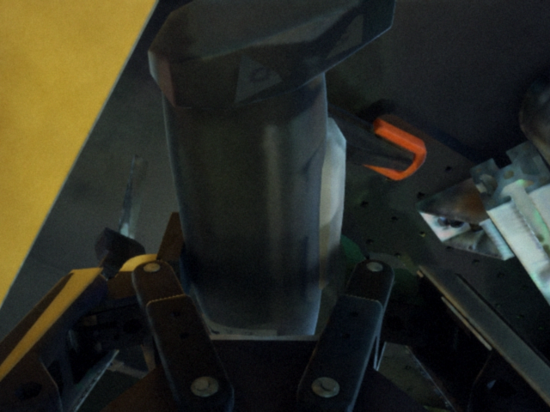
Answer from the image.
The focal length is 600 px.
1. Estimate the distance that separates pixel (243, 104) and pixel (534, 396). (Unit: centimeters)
9.1 centimeters
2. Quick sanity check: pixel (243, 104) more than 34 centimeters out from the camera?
no
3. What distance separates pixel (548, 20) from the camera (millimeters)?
322 millimeters
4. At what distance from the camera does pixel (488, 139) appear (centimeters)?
37.4 centimeters
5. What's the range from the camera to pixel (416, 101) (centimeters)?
35.5 centimeters
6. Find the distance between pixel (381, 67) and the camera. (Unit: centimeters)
33.9 centimeters
